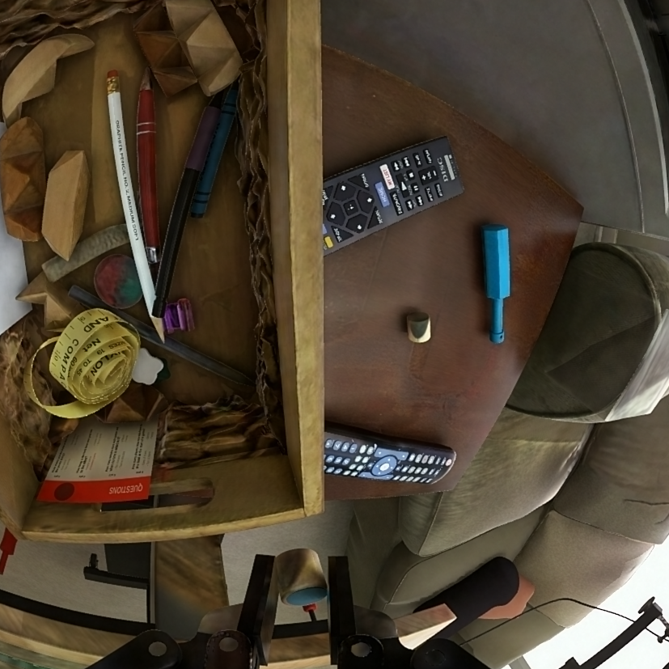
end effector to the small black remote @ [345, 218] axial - 120 millimeters
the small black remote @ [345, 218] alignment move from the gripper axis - 23 millimeters to the right; 150 millimeters up
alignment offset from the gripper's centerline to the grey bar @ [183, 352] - 83 millimeters to the left; 65 millimeters up
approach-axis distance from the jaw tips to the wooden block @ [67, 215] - 60 millimeters
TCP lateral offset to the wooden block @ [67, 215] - 135 millimeters to the left
